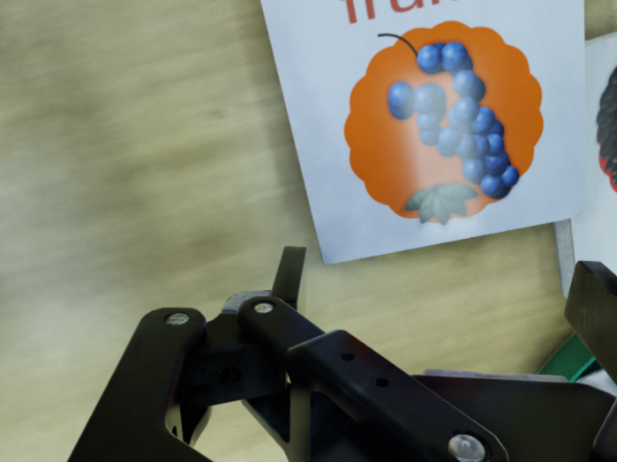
(1) Do I correct left or right to get aligned with point 491,344?
Solution: Right
(2) What move do the gripper fingers need, in their own frame, to reach point 511,294?
Solution: Right: 3.6cm, down: 2.2cm, forward: 1.8cm
(3) How should I move — left/right, up/down — so the gripper aims at point 454,301?
Solution: Right: 1.3cm, down: 2.3cm
(4) Range to point 454,301?
Solution: 19.2cm
(5) How far ahead along the tool axis is point 491,344 from the TCP?
Solution: 1.6cm
(6) up or down in the picture so the gripper points at point 491,344
Solution: Down
